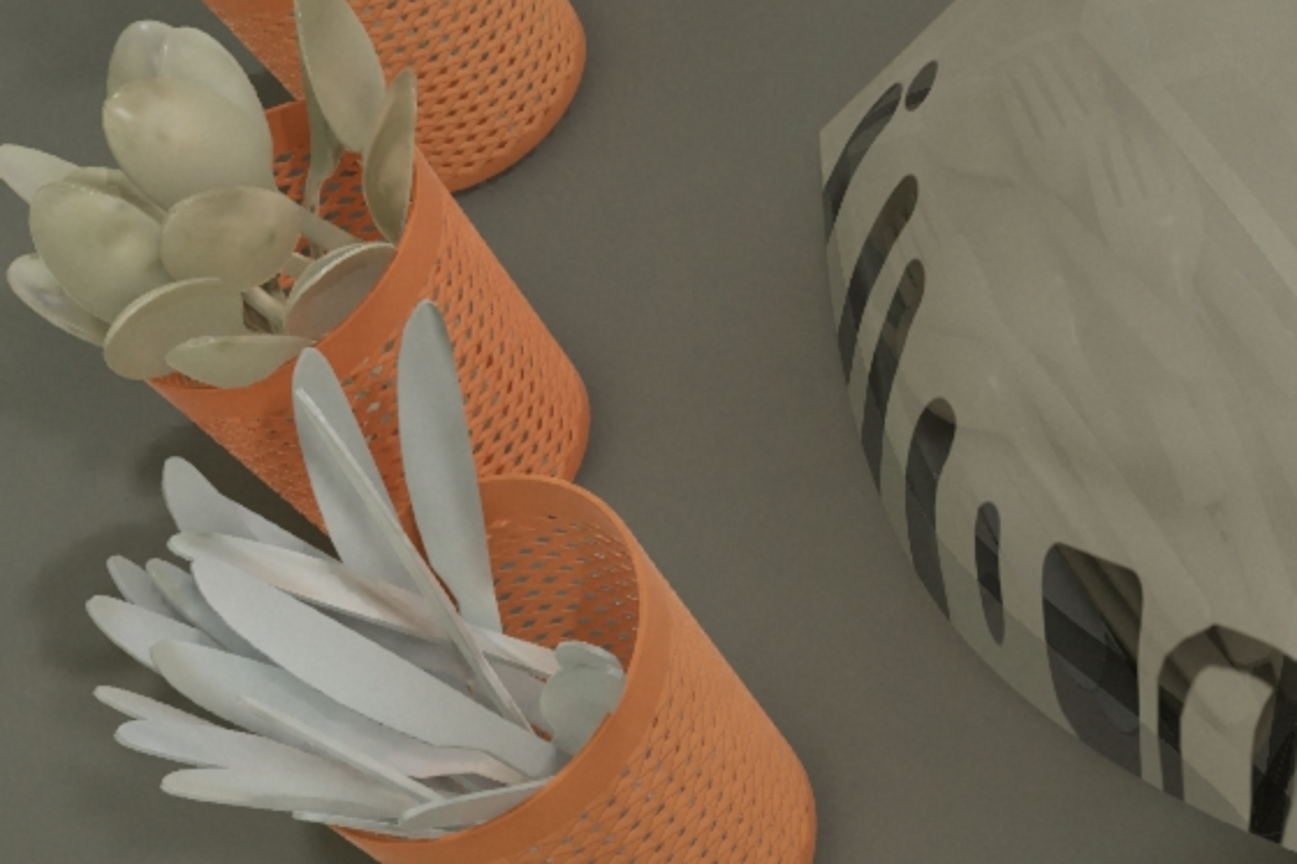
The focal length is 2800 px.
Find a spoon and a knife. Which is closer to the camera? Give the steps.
Spoon: pixel (327, 47), depth ≈ 68.6 cm
Knife: pixel (230, 591), depth ≈ 60.2 cm
Compare the depths: 60.2 < 68.6
Closer: knife
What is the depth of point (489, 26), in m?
0.818
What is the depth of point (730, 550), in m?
0.738
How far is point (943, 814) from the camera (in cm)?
66.7
